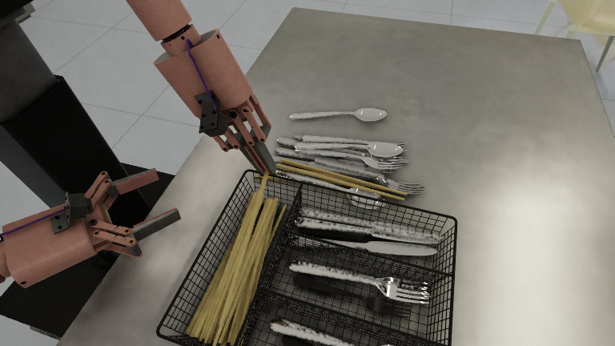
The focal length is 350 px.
How far off is the silver fork at [391, 184] from whoever took this picture?
Answer: 578 mm
Who is nearer to the camera, the black wire cutlery basket at [311, 305] or the silver knife at [300, 223]?
Answer: The black wire cutlery basket
distance camera the black fork at [310, 283]
Answer: 475 mm
Work out whether pixel [138, 201] or pixel [46, 258] is the more distant one.
Answer: Pixel [138, 201]
distance from camera to pixel [382, 42]?
Answer: 882 mm
Determine the distance from the black wire cutlery basket at [311, 305] to the black fork at [310, 283].
Answer: 60 mm
distance from camera to pixel [278, 329]?
Answer: 438 mm
